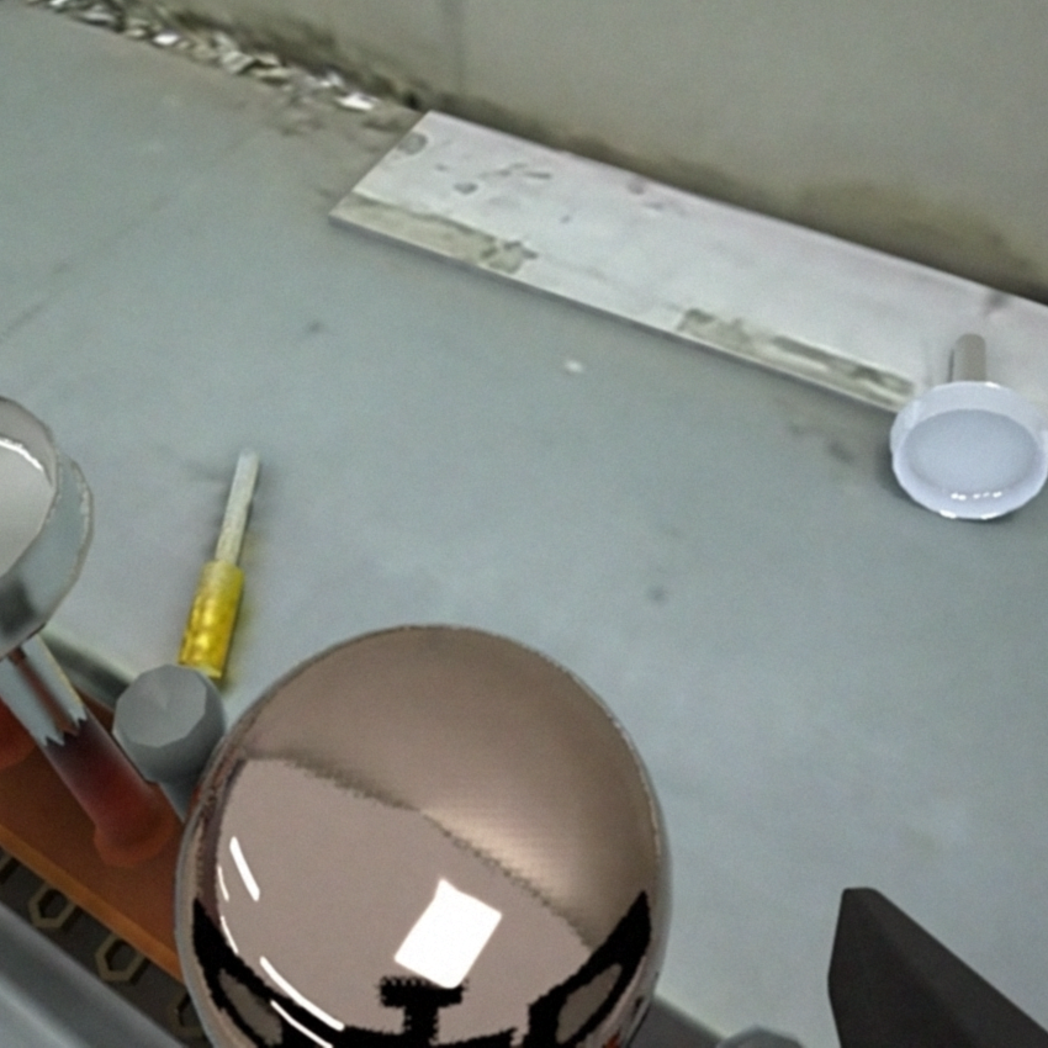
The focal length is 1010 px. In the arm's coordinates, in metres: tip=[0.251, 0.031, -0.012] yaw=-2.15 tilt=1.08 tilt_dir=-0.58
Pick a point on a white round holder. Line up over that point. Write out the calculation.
White round holder: at (968, 472)
Spot straight below the gripper: (410, 1003)
Error right in the picture ≈ 0.195 m
Error up in the picture ≈ 0.205 m
Picture right, in the arm's axes = (cos(yaw), sin(yaw)) = (cos(-2.15), sin(-2.15)) = (-0.547, -0.837)
Picture up, in the arm's axes = (-sin(yaw), cos(yaw)) = (0.837, -0.547)
Move = error right × picture right + error up × picture up = 0.195 × (-0.547, -0.837) + 0.205 × (0.837, -0.547) = (0.065, -0.275) m
Target = tip + move = (0.251, 0.031) + (0.065, -0.275) = (0.316, -0.244) m
Distance to move = √(0.065² + (-0.275)²) = 0.283 m
Lined up already (within 0.02 m)? 0.283 ≥ 0.02, so no
